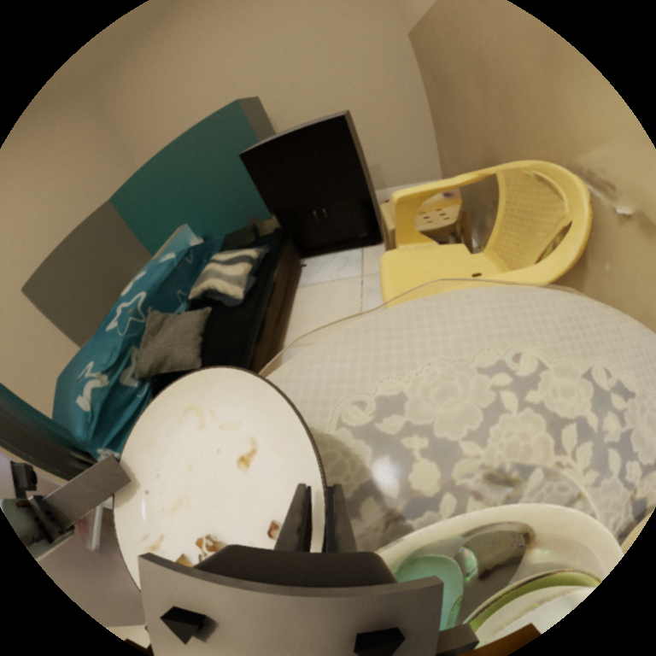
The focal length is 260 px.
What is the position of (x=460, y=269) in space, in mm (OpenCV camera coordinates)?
(425, -187, 735)

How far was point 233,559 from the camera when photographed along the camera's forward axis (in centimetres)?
2.1

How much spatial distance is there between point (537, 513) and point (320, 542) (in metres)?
0.137

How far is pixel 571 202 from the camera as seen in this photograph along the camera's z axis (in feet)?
1.045

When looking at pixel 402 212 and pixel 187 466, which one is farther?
pixel 402 212

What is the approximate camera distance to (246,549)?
2.5 cm

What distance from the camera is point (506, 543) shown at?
0.346ft

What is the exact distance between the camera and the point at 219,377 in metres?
0.188

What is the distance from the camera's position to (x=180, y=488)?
0.509ft

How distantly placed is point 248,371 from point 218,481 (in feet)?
0.283

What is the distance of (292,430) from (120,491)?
182mm

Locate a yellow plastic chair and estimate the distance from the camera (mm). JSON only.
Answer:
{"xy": [525, 195], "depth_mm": 518}

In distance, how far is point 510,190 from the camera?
1.840 feet

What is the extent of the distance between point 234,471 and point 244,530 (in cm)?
4.4

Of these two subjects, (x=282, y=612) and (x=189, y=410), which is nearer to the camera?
(x=282, y=612)

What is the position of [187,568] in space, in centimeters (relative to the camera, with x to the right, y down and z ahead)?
(-1.3, 2.2, 1.3)

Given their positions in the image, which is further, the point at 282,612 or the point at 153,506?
the point at 153,506

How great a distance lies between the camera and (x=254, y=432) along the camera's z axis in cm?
16.9
